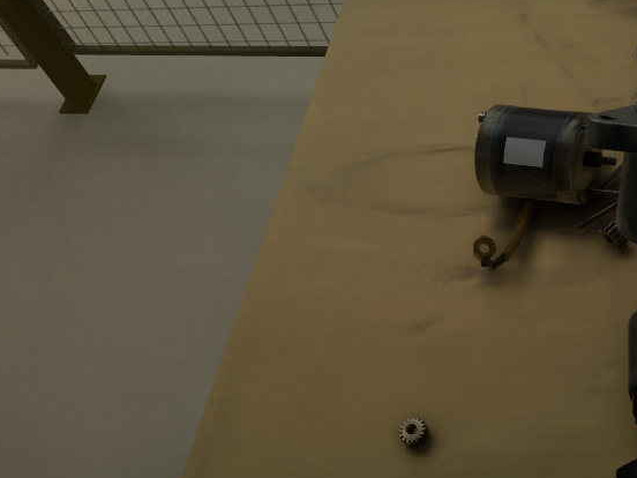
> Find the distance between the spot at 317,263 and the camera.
44.0 inches
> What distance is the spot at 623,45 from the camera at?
44.6 inches
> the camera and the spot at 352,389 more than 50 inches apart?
no
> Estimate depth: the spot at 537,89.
44.9 inches
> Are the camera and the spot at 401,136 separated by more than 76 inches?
no
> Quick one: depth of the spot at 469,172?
43.9 inches
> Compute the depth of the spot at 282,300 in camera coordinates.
43.6 inches
